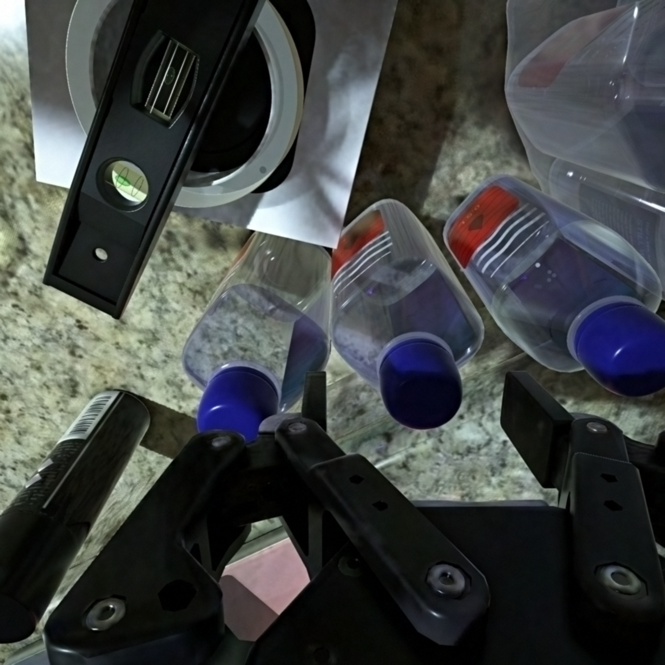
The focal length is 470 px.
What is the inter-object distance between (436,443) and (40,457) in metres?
0.366

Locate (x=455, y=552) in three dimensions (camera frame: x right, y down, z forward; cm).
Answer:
(1.9, 3.4, 7.3)

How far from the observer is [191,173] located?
0.238 m

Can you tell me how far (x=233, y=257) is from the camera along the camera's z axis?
0.335 meters

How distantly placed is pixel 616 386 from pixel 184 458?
0.146 m

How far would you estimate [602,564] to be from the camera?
0.235ft

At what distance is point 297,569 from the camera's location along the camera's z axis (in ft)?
0.938

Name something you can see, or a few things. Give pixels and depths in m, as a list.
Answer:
- cylindrical container [58, 482]: 0.299 m
- clear bottle [540, 266]: 0.196 m
- black bar [211, 37]: 0.177 m

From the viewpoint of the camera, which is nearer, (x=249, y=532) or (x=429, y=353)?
(x=249, y=532)

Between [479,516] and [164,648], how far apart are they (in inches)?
2.30

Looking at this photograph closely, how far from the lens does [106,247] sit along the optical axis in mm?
222

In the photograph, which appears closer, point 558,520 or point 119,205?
point 558,520

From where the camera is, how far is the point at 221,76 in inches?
7.19

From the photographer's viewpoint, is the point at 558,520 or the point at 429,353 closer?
the point at 558,520

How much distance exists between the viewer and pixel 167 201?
206mm

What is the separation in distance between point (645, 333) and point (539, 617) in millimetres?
121

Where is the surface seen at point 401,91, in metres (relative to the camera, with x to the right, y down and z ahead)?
(0.042, -0.146, 0.285)

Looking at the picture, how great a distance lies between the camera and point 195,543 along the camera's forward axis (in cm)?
9.1
